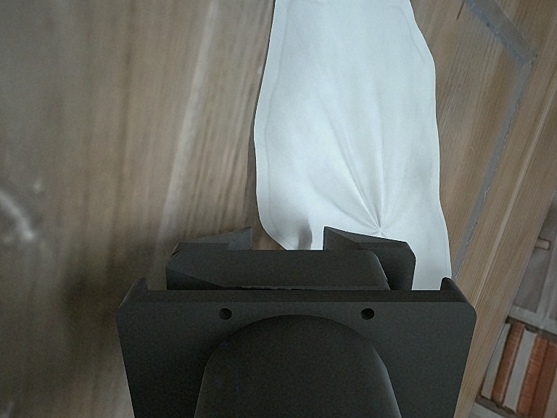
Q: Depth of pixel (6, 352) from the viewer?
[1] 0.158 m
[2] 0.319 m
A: 1
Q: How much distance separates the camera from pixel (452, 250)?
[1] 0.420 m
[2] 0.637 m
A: 1
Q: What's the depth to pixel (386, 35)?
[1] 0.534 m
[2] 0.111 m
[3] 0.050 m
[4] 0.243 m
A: 4
